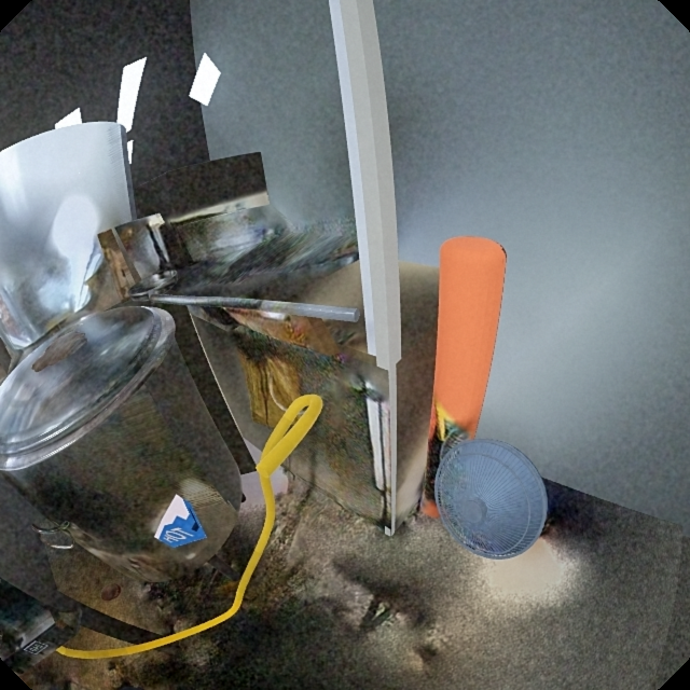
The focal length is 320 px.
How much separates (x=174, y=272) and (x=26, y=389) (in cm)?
54.9

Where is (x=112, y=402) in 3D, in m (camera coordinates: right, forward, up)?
(-0.374, 0.417, -0.093)

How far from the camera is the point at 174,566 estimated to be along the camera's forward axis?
0.56 m

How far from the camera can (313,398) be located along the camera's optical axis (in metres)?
0.46

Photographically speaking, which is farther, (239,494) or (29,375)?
(239,494)

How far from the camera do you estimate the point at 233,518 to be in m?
0.72

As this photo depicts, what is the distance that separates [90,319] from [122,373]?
36.7 centimetres

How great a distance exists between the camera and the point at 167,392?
53.7 centimetres

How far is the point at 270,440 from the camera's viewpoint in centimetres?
48.5

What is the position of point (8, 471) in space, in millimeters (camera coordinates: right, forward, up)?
(-565, 292, -213)

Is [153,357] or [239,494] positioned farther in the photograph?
[239,494]

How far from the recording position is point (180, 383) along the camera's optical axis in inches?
23.47

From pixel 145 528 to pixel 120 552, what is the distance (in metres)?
0.11

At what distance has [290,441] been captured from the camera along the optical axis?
0.34 meters

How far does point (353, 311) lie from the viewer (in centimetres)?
48.4

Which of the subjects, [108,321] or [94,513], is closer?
[94,513]

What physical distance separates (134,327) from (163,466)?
288mm
